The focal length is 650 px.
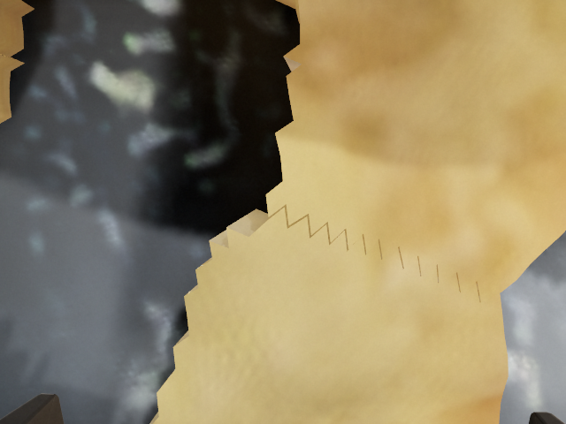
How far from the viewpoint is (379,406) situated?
13.4 cm

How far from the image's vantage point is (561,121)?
0.13 meters

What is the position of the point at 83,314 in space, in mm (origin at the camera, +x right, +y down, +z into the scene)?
(-49, 25, 158)

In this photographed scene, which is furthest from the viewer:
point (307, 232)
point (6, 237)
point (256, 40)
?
point (256, 40)

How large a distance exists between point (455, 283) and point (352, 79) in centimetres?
4.6

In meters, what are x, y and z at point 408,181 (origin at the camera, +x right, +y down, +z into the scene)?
(0.026, -0.006, 0.132)

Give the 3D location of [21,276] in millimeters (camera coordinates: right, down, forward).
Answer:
(-63, 16, 157)

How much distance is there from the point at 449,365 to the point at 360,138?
0.162ft

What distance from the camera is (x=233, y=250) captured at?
12.0 centimetres

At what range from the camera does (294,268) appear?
12.0 cm

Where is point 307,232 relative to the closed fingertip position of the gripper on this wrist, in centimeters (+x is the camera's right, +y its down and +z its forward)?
(0.3, -3.3, 1.1)

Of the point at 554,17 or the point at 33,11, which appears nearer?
the point at 554,17

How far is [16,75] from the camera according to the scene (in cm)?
16.5

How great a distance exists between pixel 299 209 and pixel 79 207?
7.1cm

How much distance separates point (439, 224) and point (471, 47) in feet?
0.12

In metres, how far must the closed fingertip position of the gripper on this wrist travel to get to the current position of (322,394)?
0.02

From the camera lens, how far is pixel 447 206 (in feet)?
0.43

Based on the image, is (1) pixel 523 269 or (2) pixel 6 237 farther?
(2) pixel 6 237

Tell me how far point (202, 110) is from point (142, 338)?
2.44 inches

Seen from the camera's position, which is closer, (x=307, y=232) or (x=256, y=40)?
(x=307, y=232)

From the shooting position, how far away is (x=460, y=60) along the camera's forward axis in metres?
0.13

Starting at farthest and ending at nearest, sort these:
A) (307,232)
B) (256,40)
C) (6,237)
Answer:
(256,40)
(6,237)
(307,232)

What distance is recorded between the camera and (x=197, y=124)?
0.17 metres

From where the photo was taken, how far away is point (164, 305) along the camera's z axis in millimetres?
162

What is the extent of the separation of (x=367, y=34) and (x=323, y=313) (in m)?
0.05

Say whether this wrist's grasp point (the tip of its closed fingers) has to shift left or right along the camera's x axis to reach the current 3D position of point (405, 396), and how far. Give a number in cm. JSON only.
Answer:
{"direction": "right", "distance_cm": 2.4}
